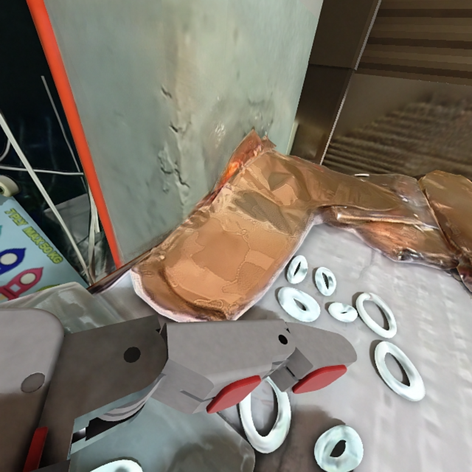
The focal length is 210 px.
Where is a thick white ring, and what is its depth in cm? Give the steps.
Position in the image: (342, 462)
Edges: (314, 448), (362, 448)
Size in pixels = 362 − 314 = 48 px
Physical size ≈ 3.2 cm
Distance from the camera = focal length × physical size / size in pixels = 210 × 3.2 / 48 = 14.0 cm
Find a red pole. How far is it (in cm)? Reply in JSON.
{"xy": [37, 8], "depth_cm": 28.6}
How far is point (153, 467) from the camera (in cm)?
11.1
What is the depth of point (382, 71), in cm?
44.9
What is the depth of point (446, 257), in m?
0.312
